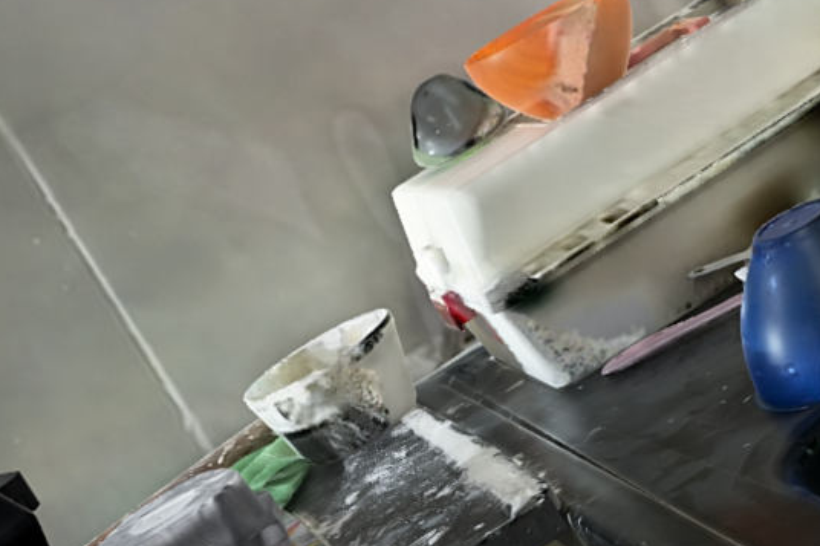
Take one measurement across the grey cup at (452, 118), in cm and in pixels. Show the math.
Actual size ≈ 6.2 cm
Opposite edges: (431, 76), (468, 151)
Size in pixels = √((468 − 431)² + (151 − 76)²) = 84 px
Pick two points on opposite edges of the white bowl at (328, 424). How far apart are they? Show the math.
Actual size ≈ 10.3 cm
Opposite edges: (274, 431), (403, 353)
Size in pixels = √((403 − 274)² + (431 − 353)²) = 151 px
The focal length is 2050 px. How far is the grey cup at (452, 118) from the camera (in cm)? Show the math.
Distance from the camera = focal length × actual size ÷ size in pixels = 2050 × 6.2 ÷ 84 = 151.3 cm
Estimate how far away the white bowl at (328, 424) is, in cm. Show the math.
Distance from the camera = focal length × actual size ÷ size in pixels = 2050 × 10.3 ÷ 151 = 139.8 cm
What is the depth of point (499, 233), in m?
1.322
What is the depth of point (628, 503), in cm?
104.9
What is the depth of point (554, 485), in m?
1.142
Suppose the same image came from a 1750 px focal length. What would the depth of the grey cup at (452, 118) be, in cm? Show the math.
Distance from the camera = focal length × actual size ÷ size in pixels = 1750 × 6.2 ÷ 84 = 129.2 cm
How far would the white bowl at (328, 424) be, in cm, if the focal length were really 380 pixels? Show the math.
Distance from the camera = focal length × actual size ÷ size in pixels = 380 × 10.3 ÷ 151 = 25.9 cm
